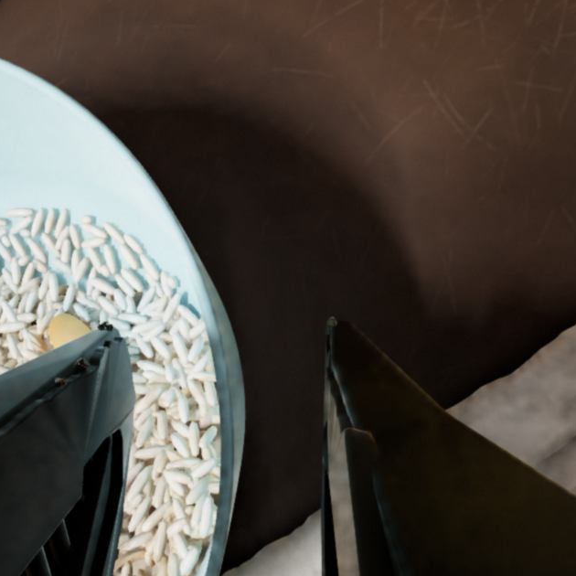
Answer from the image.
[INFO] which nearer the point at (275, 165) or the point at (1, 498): point at (1, 498)
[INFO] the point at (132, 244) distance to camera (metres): 0.13
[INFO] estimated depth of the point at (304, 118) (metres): 0.13
